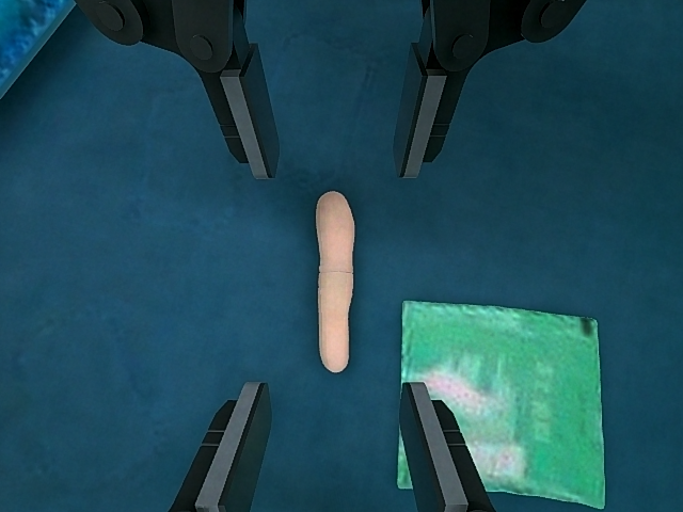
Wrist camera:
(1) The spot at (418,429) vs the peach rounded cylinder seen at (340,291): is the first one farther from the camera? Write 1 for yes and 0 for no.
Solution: 0
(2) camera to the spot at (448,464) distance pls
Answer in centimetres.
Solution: 7.2 centimetres
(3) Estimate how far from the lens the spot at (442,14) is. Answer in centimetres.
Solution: 6.6 centimetres
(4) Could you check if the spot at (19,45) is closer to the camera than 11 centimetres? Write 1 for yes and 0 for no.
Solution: 0
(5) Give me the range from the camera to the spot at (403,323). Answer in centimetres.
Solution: 14.6 centimetres
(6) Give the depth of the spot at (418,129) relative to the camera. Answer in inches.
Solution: 3.6 inches
